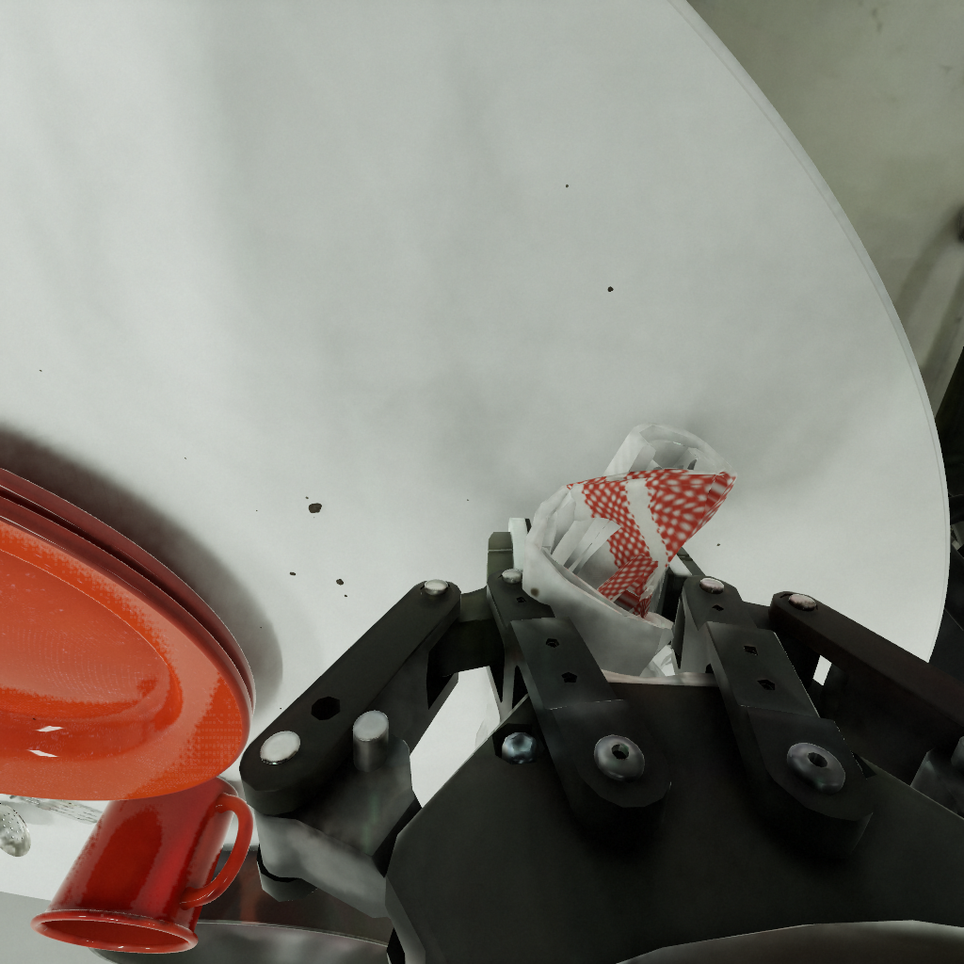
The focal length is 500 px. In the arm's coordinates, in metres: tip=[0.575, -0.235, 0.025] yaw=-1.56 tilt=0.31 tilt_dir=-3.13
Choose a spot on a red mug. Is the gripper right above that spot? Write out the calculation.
Red mug: at (141, 903)
Going straight down, the gripper lands at: (566, 500)
Gap right in the image: about -0.216 m
Gap up in the image: about -0.249 m
Image right, in the arm's axes = (cos(yaw), sin(yaw)) = (cos(-1.56), sin(-1.56)) = (0.011, -1.000)
Image up, in the arm's axes = (-sin(yaw), cos(yaw)) = (1.000, 0.011)
Move = gap right * image right + gap up * image up = -0.216 * (0.011, -1.000) + (-0.249) * (1.000, 0.011) = (-0.251, 0.213) m
New position = tip + move = (0.575, -0.235) + (-0.251, 0.213) = (0.324, -0.022) m
Distance to move = sqrt((-0.251)^2 + 0.213^2) = 0.329 m
Lined up (within 0.02 m)? 0.329 >= 0.02, so no
